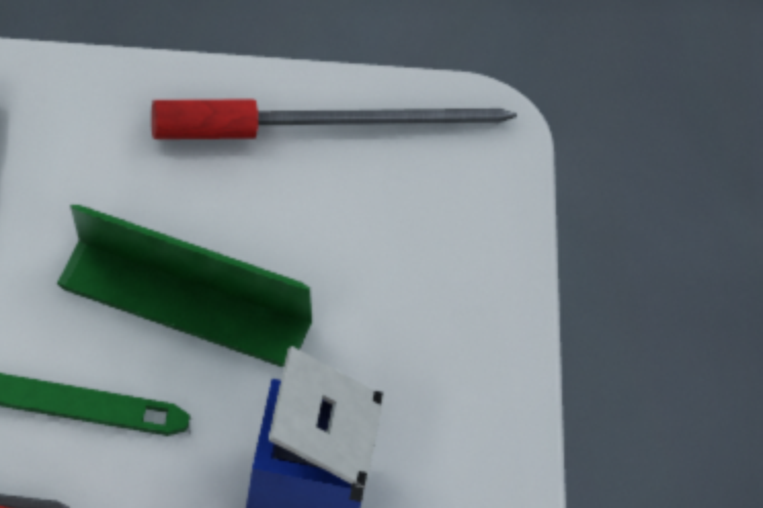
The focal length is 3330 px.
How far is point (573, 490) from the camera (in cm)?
223.5
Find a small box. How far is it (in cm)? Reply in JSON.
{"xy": [318, 425], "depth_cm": 125.9}
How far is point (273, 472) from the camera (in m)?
1.227
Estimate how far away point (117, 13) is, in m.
2.457
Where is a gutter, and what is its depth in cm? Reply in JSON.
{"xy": [251, 314], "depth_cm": 131.8}
